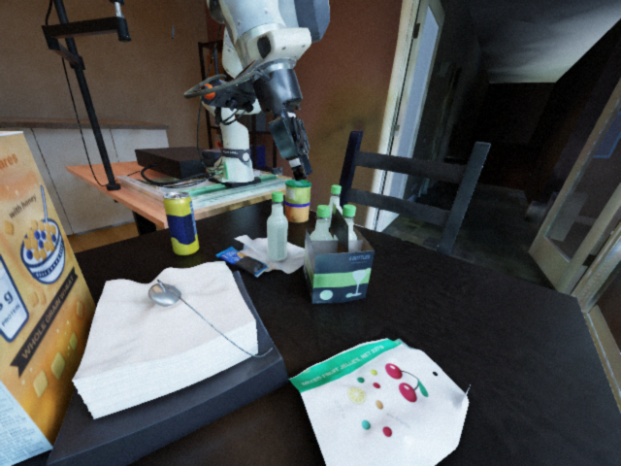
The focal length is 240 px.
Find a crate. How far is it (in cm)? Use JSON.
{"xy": [326, 278], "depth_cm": 43.4}
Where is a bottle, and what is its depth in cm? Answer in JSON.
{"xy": [276, 244], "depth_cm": 55.6}
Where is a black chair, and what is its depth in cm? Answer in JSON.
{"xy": [381, 160], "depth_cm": 78.7}
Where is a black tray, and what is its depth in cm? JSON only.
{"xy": [108, 438], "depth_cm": 22.2}
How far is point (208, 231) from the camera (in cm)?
70.9
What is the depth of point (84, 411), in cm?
24.3
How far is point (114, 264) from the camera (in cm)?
53.2
